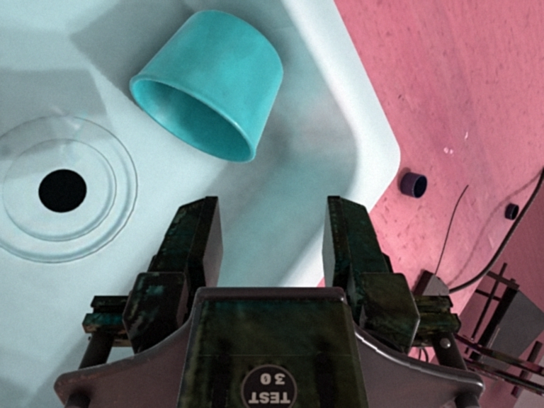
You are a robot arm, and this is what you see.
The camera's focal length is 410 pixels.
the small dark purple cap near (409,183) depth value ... 366 mm.
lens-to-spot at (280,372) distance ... 64 mm.
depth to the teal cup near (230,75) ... 163 mm.
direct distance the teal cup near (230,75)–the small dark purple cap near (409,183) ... 248 mm.
